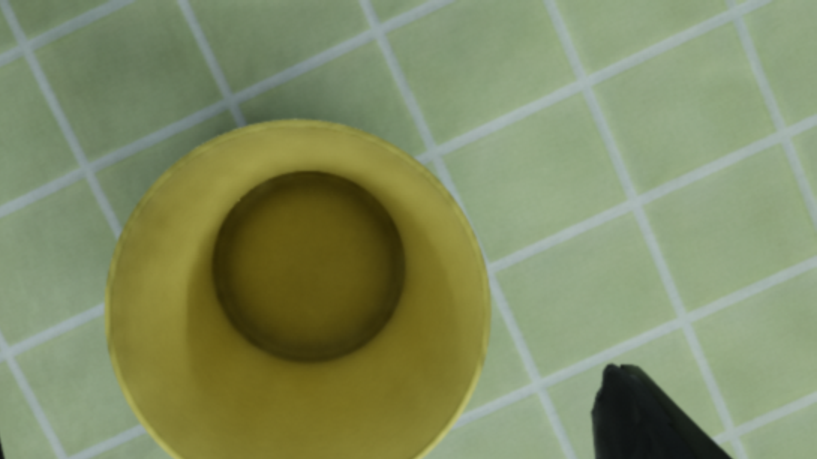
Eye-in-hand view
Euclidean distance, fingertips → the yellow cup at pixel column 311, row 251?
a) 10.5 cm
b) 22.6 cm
a
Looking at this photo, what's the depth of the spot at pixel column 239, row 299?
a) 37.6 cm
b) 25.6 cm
b
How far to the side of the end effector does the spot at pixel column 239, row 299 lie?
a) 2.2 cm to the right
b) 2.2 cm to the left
b
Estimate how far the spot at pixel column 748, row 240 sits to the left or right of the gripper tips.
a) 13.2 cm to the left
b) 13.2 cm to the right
b
